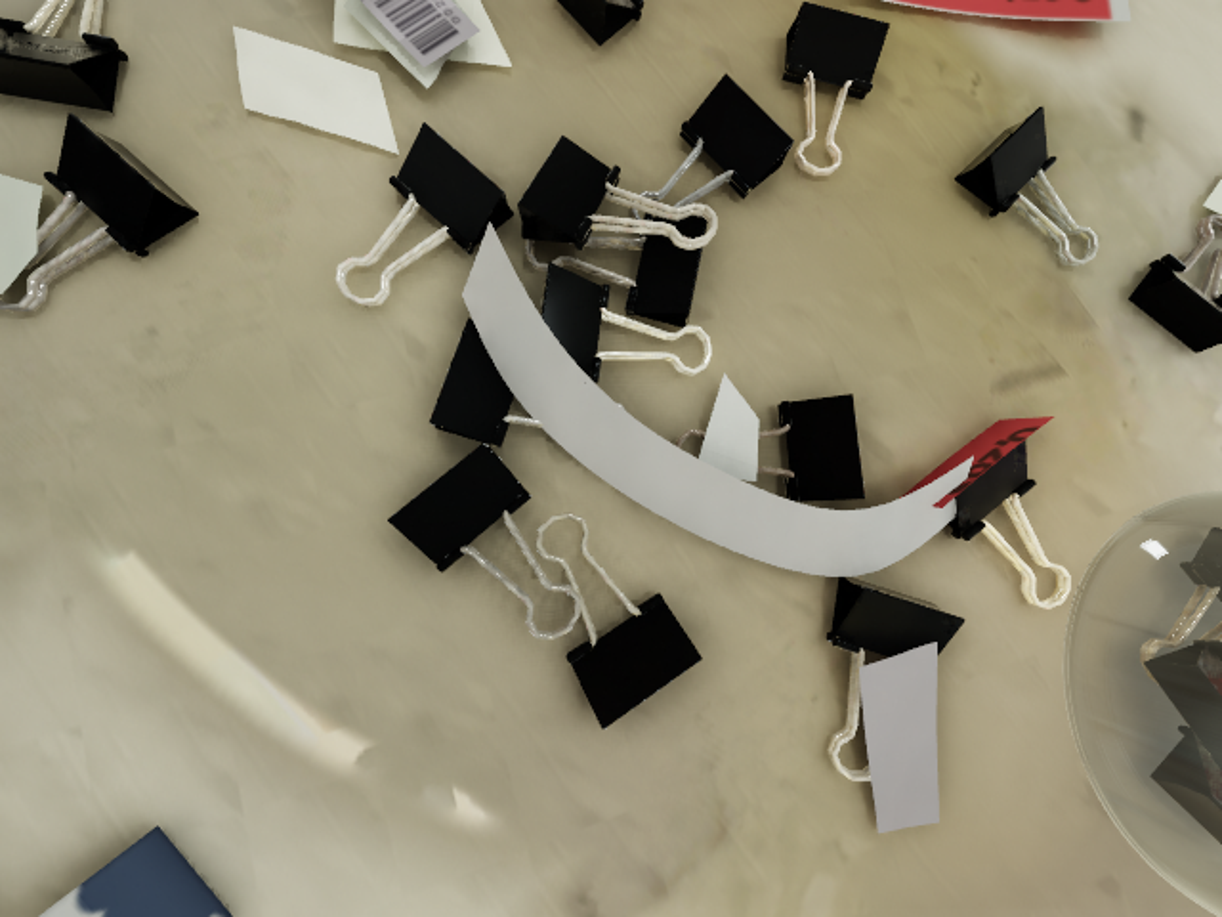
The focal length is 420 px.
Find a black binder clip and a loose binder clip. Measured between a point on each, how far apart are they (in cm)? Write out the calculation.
Black binder clip: pixel (990, 476), depth ≈ 10.2 cm
Loose binder clip: pixel (757, 151), depth ≈ 10.9 cm
Difference in the image plane ≈ 10.1 cm
Depth difference = 10.9 − 10.2 = 0.7 cm
Straight-line distance = √(difference in the image plane² + depth difference²) = √(10.1² + 0.7²) = 10.1 cm
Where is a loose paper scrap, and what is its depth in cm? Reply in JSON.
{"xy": [667, 470], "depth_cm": 9.4}
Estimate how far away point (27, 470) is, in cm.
9.0
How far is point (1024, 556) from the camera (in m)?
0.109
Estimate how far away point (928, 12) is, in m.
0.129
